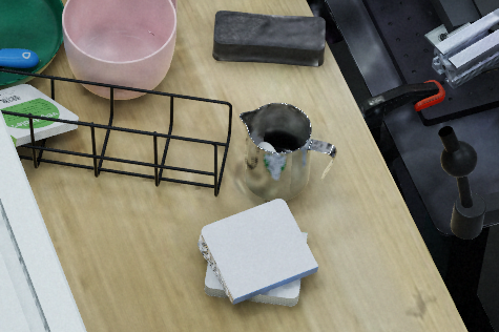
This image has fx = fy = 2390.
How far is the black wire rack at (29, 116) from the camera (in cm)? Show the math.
Actual size ~ 9.7 cm
Opposite edges: (105, 172), (118, 85)
Size in pixels = sqrt((118 - 105)**2 + (172 - 85)**2) = 88 px
Distance = focal length * actual size / size in pixels = 2390 * 9.7 / 88 = 263.4 cm
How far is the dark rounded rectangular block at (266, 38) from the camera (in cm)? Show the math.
Actual size ~ 12.7 cm
Opposite edges: (213, 35), (325, 42)
Size in pixels = sqrt((325 - 213)**2 + (42 - 35)**2) = 112 px
Distance = focal length * actual size / size in pixels = 2390 * 12.7 / 112 = 271.0 cm
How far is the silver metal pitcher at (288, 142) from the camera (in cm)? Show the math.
Actual size ~ 10.6 cm
Opposite edges: (286, 103), (291, 198)
Size in pixels = sqrt((291 - 286)**2 + (198 - 103)**2) = 95 px
Distance = focal length * actual size / size in pixels = 2390 * 10.6 / 95 = 266.7 cm
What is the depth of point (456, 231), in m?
2.22
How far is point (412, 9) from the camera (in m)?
2.82
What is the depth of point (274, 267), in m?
2.52
